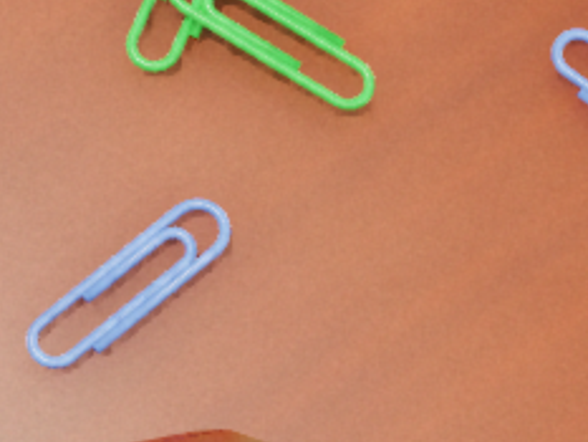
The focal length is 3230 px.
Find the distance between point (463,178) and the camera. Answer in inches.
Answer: around 14.9 inches
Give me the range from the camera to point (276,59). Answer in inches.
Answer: around 14.8 inches
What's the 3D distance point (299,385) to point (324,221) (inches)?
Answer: around 0.8 inches
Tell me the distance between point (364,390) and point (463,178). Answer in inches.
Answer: around 1.1 inches
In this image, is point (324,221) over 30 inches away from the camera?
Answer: no
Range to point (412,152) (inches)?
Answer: around 14.9 inches
